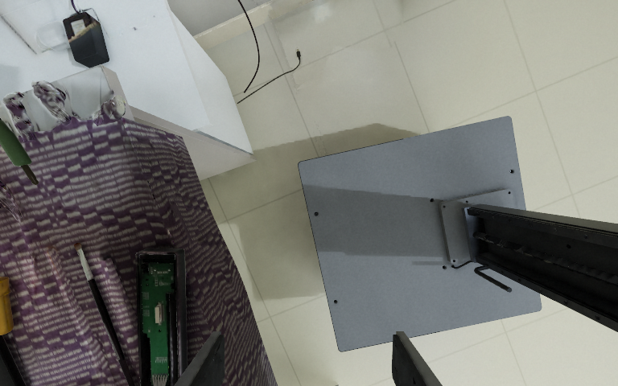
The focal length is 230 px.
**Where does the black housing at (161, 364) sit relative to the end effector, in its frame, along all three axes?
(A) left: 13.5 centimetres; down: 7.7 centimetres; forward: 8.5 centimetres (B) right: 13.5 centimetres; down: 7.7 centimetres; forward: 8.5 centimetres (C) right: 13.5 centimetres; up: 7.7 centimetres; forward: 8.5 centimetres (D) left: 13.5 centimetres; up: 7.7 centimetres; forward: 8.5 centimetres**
(A) left: 13.5 centimetres; down: 7.7 centimetres; forward: 8.5 centimetres

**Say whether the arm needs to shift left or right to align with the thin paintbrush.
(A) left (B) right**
(A) left

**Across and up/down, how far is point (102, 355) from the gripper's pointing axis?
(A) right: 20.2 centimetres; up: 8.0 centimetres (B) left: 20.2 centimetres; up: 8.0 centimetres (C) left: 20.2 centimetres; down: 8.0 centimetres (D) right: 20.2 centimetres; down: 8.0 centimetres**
(C) left: 20.2 centimetres; down: 8.0 centimetres

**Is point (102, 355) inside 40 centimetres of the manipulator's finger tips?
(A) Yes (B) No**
(A) Yes

